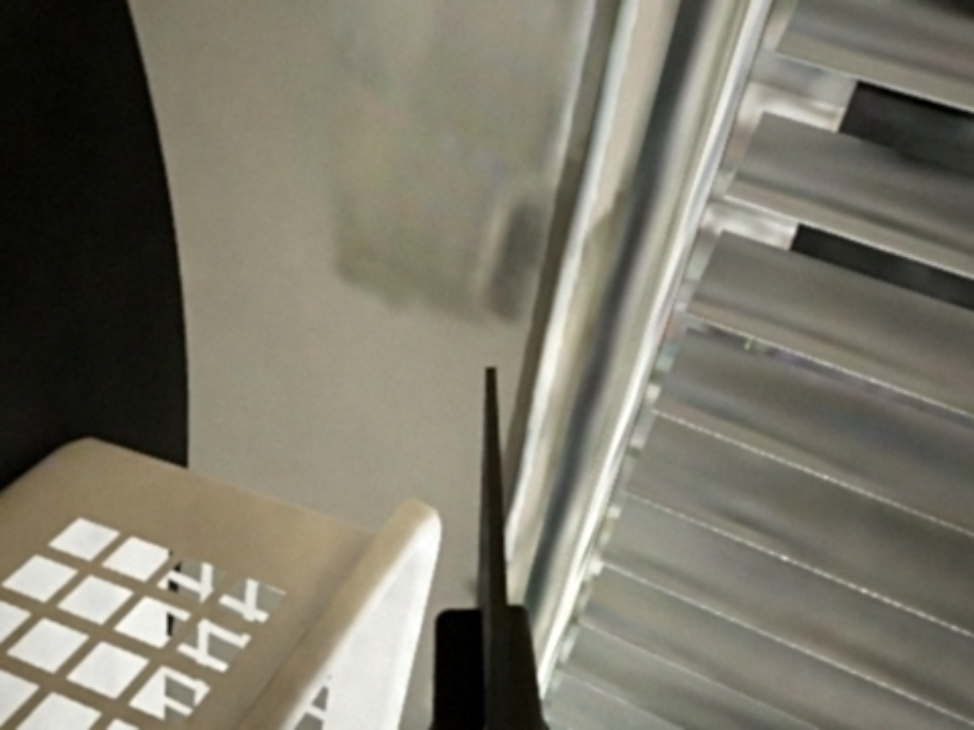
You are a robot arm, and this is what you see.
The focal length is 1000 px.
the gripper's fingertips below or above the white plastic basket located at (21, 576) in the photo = Below.
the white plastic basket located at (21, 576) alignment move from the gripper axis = 14.4 centimetres left, 9.2 centimetres down.
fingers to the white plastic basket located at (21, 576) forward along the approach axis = 16.6 centimetres.
